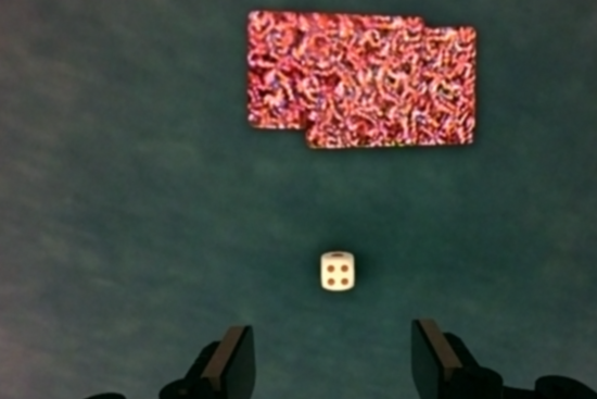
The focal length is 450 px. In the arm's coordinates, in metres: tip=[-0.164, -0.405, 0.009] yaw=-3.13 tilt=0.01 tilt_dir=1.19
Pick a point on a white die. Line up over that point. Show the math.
White die: at (333, 266)
Going straight down, the gripper lands at: (332, 278)
Error right in the image: about 0.001 m
Error up in the image: about 0.006 m
Image right, in the arm's axes = (cos(yaw), sin(yaw)) = (cos(-3.13), sin(-3.13)) = (-1.000, -0.012)
Image up, in the arm's axes = (-sin(yaw), cos(yaw)) = (0.012, -1.000)
Move = error right * image right + error up * image up = 0.001 * (-1.000, -0.012) + 0.006 * (0.012, -1.000) = (-0.001, -0.006) m
Target = tip + move = (-0.164, -0.405) + (-0.001, -0.006) = (-0.165, -0.411) m
Distance to move = sqrt((-0.001)^2 + (-0.006)^2) = 0.006 m
Lined up before the move (within 0.02 m)? 0.006 < 0.02, so yes
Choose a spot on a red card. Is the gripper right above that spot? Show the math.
Red card: at (277, 89)
Going straight down, the gripper lands at: (332, 278)
Error right in the image: about -0.024 m
Error up in the image: about 0.095 m
Image right, in the arm's axes = (cos(yaw), sin(yaw)) = (cos(-3.13), sin(-3.13)) = (-1.000, -0.012)
Image up, in the arm's axes = (-sin(yaw), cos(yaw)) = (0.012, -1.000)
Move = error right * image right + error up * image up = -0.024 * (-1.000, -0.012) + 0.095 * (0.012, -1.000) = (0.025, -0.095) m
Target = tip + move = (-0.164, -0.405) + (0.025, -0.095) = (-0.139, -0.500) m
Distance to move = sqrt(0.025^2 + (-0.095)^2) = 0.098 m
Lined up (within 0.02 m)? 0.098 >= 0.02, so no
